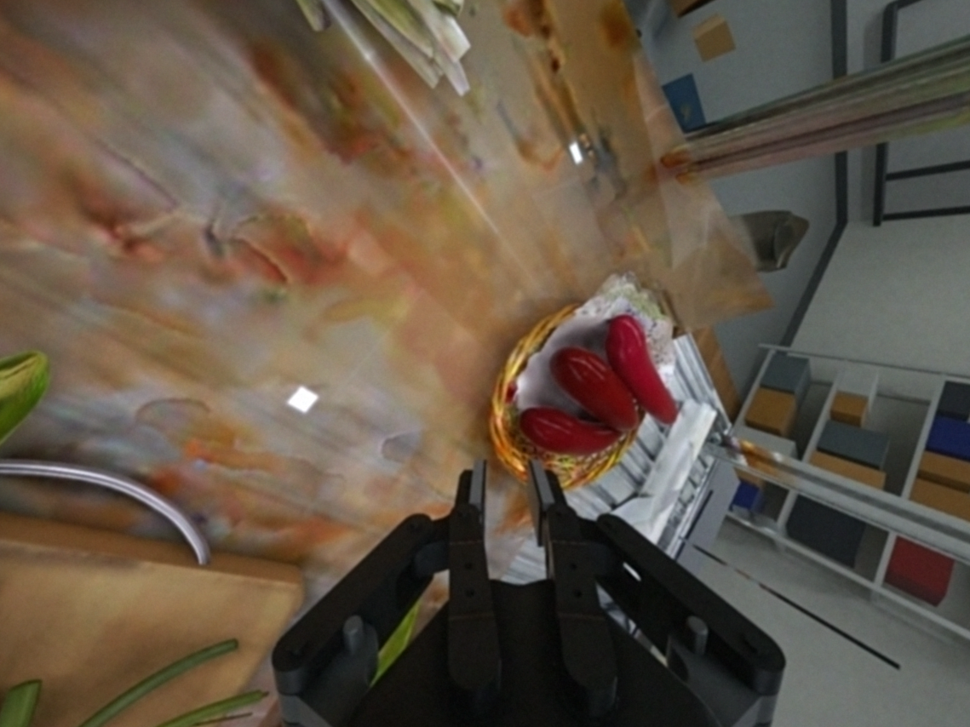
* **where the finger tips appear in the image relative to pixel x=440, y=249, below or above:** below
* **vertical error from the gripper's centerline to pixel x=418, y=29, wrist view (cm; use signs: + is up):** 22
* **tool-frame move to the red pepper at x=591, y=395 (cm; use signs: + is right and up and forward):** 8, 1, 10
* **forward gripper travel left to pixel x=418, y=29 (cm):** 2
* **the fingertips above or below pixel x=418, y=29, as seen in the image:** below
